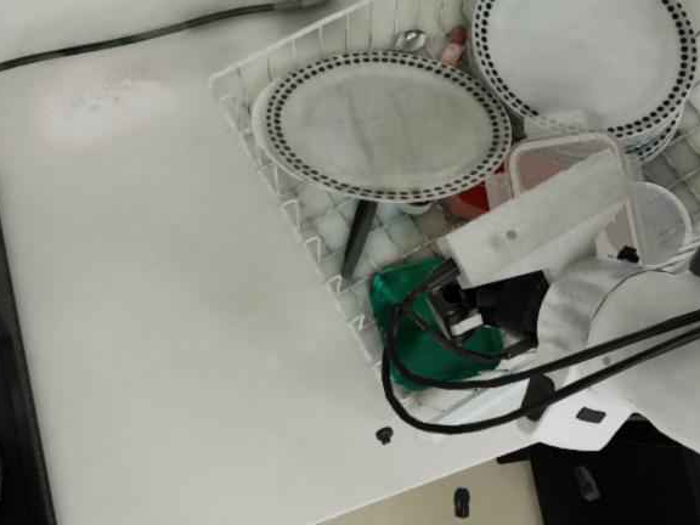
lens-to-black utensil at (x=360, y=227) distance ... 0.645 m
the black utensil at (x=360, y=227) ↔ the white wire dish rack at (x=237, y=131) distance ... 0.171 m
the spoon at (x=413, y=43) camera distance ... 0.720 m
